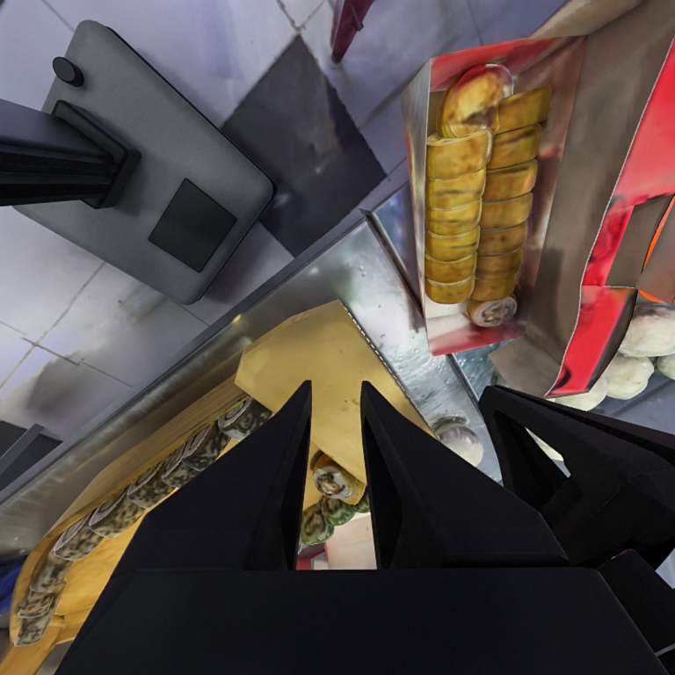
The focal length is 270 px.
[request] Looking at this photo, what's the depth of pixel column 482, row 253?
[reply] 234 millimetres
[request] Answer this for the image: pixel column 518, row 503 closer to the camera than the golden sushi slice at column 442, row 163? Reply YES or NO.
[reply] YES
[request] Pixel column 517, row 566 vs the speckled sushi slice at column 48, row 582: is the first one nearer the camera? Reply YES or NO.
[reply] YES
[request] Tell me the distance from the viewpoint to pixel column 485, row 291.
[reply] 249 millimetres
